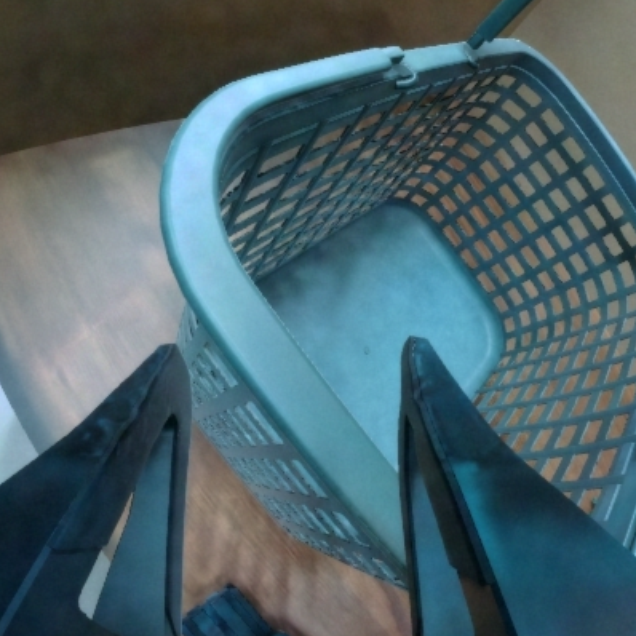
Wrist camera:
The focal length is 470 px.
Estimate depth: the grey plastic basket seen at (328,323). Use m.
0.449
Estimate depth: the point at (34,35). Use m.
0.271
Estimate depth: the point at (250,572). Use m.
0.362
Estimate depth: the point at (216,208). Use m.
0.137
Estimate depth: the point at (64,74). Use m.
0.326
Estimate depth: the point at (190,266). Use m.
0.127
